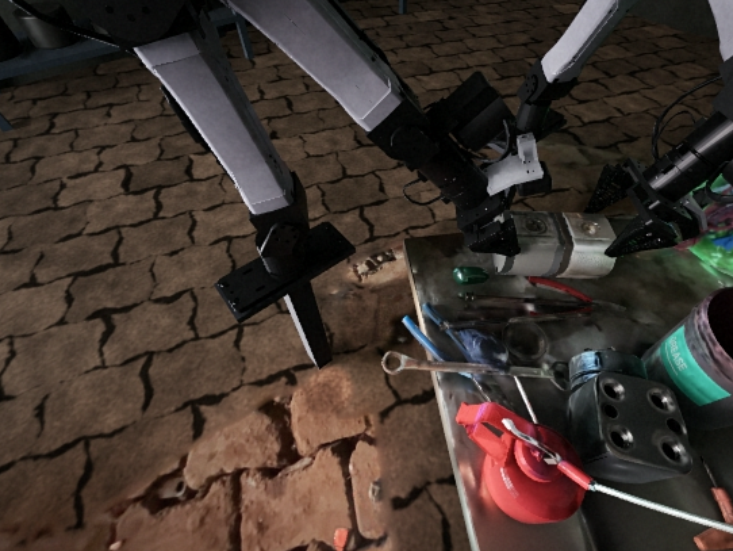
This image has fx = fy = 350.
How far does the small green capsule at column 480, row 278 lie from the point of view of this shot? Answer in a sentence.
The camera sees the small green capsule at column 480, row 278 at a depth of 54.0 centimeters.
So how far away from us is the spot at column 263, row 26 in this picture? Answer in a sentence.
The spot at column 263, row 26 is at a depth of 28.4 centimeters.
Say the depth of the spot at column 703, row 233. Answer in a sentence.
From where the picture was taken, the spot at column 703, row 233 is about 54.3 centimeters away.
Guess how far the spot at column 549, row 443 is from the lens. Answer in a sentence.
The distance from the camera to the spot at column 549, row 443 is 34.2 centimeters.
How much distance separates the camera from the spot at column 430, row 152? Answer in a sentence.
The spot at column 430, row 152 is at a depth of 38.9 centimeters.
